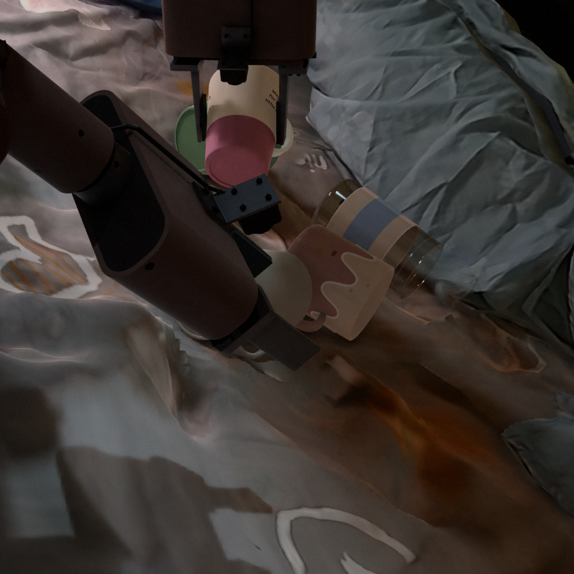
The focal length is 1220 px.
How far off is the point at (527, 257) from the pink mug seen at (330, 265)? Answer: 0.32 metres
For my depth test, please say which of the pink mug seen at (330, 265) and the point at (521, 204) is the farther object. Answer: the point at (521, 204)
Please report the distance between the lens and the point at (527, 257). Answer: 1.37 metres
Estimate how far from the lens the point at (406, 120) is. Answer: 1.49 metres
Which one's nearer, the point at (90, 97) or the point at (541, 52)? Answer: the point at (90, 97)
